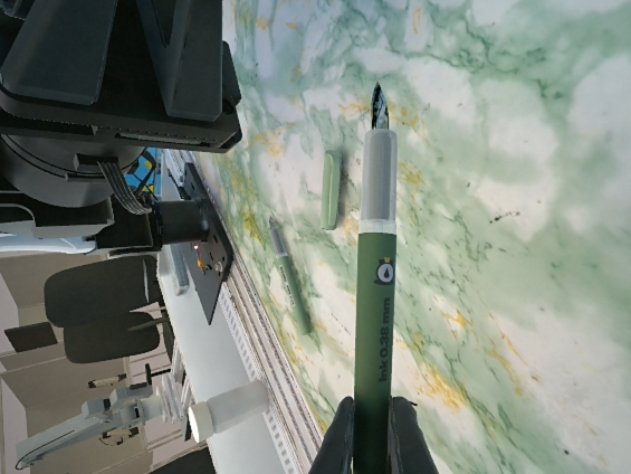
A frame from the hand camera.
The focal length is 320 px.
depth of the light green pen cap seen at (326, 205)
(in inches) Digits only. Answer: 9.7
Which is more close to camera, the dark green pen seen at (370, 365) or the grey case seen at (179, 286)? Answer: dark green pen
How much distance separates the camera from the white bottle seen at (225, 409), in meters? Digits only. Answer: 0.387
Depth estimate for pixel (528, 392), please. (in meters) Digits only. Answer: 0.139
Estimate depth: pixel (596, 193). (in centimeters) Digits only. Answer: 11.3
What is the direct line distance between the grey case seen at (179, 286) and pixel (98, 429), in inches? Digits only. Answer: 22.5
